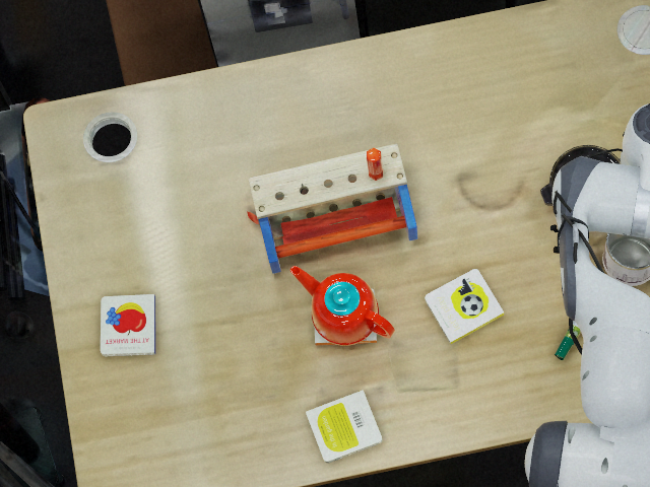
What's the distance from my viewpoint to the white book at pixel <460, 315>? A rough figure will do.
about 2.9 metres

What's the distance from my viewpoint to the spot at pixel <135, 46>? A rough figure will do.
about 3.8 metres

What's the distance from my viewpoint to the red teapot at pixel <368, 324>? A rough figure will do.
about 2.9 metres

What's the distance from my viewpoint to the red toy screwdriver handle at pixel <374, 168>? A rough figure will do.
about 2.9 metres

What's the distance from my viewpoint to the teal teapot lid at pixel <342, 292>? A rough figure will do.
about 2.8 metres

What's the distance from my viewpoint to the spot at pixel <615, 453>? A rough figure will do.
about 2.2 metres

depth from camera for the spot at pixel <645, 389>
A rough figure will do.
about 2.2 metres

